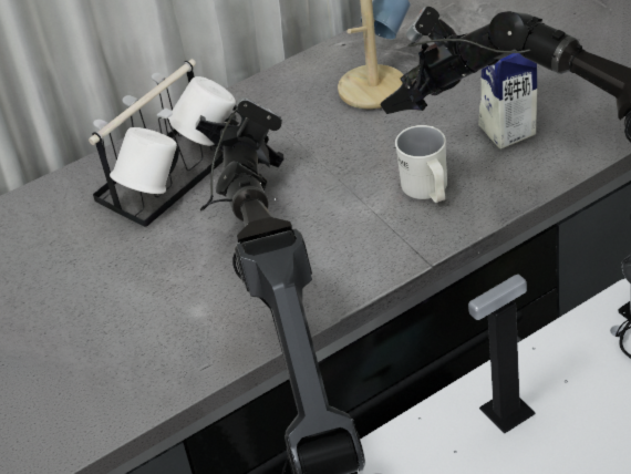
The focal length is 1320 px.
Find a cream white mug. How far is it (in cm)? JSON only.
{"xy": [415, 183], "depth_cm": 217.6}
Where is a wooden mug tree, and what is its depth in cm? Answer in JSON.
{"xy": [373, 90], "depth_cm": 242.4}
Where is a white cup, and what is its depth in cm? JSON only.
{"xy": [146, 155], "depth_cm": 215.4}
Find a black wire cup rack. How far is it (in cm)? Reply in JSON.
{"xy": [134, 104], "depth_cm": 221.1}
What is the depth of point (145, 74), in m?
2.451
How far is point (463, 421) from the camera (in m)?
1.961
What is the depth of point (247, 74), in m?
2.581
